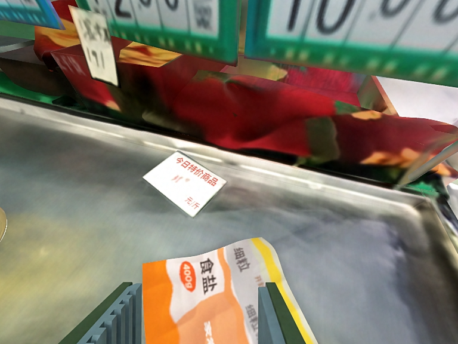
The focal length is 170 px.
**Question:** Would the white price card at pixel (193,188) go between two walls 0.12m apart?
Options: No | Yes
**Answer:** Yes

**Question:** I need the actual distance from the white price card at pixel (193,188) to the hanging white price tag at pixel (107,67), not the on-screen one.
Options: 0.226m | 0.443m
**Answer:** 0.226m

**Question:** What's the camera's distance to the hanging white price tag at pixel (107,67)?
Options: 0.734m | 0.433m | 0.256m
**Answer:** 0.256m

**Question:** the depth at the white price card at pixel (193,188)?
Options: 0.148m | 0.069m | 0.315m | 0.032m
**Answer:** 0.315m

